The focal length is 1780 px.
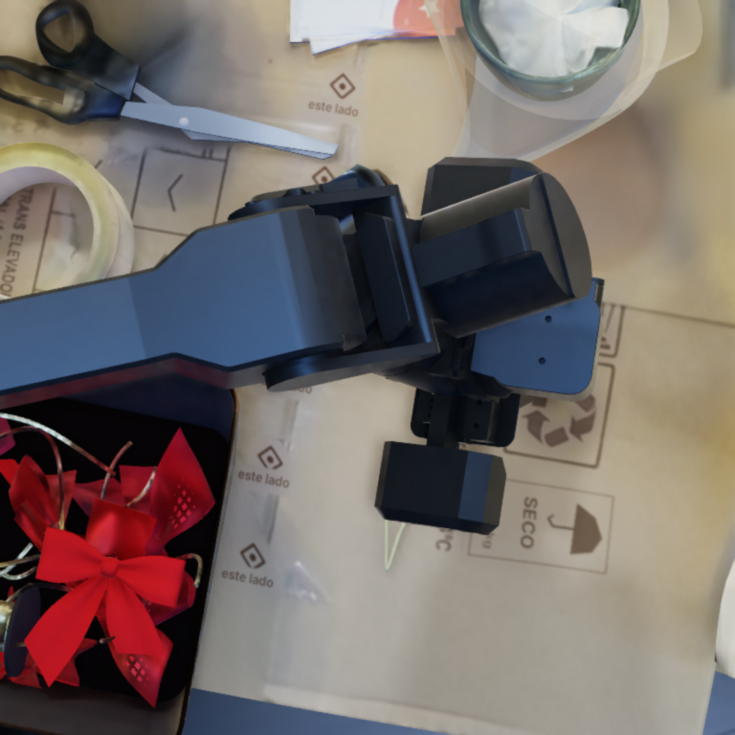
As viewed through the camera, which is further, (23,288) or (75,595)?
(23,288)

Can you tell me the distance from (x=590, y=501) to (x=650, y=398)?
6.7cm

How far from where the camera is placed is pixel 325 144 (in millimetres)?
1040

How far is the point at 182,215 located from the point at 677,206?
0.942ft

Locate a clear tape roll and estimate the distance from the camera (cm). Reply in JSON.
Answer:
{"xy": [113, 236], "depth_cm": 100.6}

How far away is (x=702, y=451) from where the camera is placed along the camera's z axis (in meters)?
1.003

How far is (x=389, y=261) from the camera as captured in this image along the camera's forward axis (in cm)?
75.6

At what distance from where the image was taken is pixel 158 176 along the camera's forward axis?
1053 millimetres

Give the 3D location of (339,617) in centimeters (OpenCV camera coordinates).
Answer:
(-1.6, 14.1, 100.8)

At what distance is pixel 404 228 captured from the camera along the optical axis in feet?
2.506

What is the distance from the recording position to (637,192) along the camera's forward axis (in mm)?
1024

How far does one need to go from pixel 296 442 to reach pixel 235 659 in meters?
0.128

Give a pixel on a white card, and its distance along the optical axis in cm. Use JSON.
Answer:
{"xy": [326, 42], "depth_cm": 104.7}

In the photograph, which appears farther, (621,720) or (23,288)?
(23,288)

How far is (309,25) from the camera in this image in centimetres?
104.6

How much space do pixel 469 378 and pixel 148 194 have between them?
0.967 ft

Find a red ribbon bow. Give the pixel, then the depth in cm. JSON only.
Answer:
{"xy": [85, 561], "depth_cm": 96.1}

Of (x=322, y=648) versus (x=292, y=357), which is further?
(x=322, y=648)

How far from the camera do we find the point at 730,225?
3.336 ft

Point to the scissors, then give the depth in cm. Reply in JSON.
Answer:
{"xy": [106, 75], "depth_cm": 105.4}

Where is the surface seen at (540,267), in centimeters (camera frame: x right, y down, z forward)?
(7.2, -4.2, 74.7)
